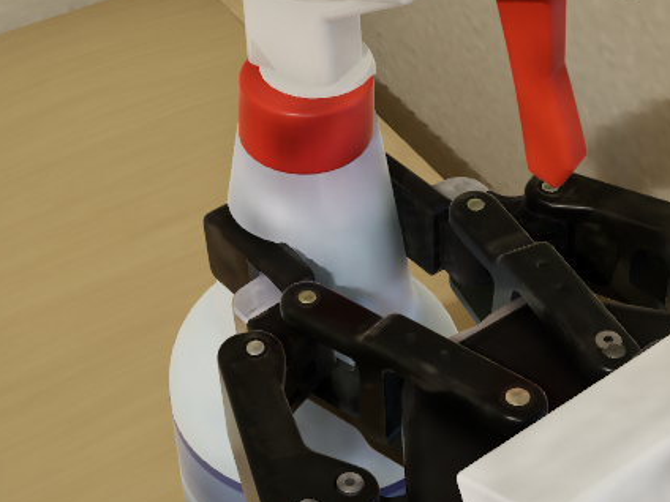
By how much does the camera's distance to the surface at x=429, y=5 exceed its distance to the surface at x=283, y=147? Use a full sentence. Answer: The distance from the camera to the surface at x=429, y=5 exceeds that to the surface at x=283, y=147 by 20.6 in.
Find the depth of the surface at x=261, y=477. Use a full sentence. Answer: From where the picture was taken, the surface at x=261, y=477 is about 11.0 in away.
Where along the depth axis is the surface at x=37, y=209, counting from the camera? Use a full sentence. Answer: Along the camera's viewing axis, the surface at x=37, y=209 is 27.3 in out.
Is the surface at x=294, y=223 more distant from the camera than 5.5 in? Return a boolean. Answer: true
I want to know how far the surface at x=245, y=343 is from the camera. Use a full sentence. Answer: From the viewpoint of this photo, the surface at x=245, y=343 is 12.2 in away.
